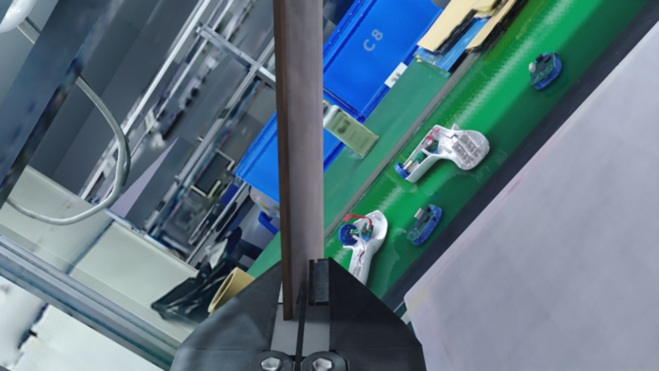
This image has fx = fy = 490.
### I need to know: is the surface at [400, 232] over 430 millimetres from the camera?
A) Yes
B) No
A

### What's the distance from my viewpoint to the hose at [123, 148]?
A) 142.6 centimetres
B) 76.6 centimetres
B

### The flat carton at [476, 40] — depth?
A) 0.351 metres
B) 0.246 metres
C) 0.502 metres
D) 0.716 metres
D

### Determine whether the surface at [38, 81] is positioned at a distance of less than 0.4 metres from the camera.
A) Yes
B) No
B

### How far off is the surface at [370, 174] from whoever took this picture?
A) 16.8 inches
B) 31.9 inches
B

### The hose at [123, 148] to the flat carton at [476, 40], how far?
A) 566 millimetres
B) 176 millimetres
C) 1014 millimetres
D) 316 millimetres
A

